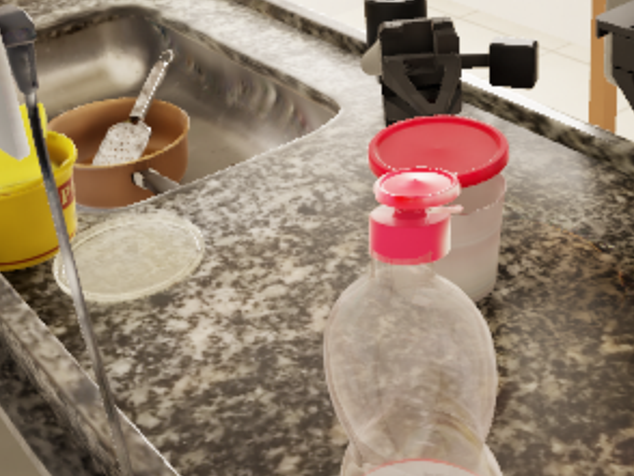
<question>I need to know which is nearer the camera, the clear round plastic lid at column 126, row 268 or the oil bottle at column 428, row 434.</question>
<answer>oil bottle</answer>
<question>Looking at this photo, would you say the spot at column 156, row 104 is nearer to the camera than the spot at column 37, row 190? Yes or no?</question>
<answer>no</answer>
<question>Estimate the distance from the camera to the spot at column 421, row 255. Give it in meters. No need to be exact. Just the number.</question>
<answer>0.44</answer>
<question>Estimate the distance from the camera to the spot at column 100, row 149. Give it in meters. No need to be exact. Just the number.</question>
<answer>1.36</answer>
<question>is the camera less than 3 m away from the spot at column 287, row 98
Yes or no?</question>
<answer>yes</answer>
